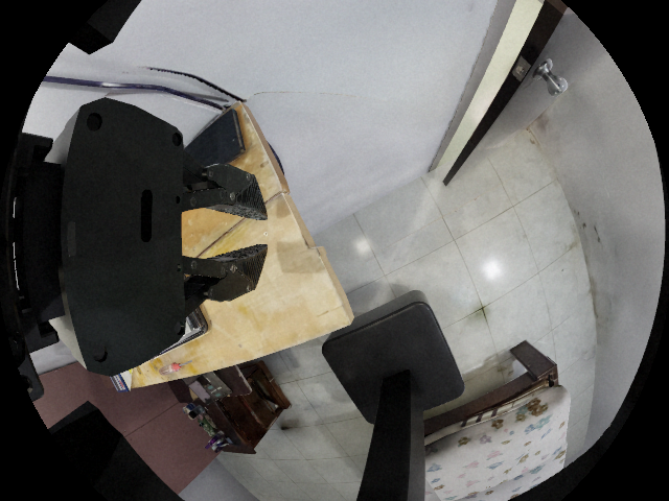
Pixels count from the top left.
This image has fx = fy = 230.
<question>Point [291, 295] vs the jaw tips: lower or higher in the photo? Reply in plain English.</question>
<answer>Point [291, 295] is lower in the photo.</answer>
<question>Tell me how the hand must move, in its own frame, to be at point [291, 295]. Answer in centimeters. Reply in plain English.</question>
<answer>Shift 2.4 cm right, 6.1 cm down and 1.2 cm forward.</answer>
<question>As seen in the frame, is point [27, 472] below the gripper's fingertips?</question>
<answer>Yes.</answer>
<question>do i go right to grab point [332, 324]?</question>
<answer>yes</answer>
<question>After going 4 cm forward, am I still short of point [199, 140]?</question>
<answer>no</answer>
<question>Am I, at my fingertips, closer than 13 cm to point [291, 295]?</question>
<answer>yes</answer>
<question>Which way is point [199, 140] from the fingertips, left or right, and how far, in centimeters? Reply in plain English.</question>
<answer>Looks like 10.1 cm left.</answer>
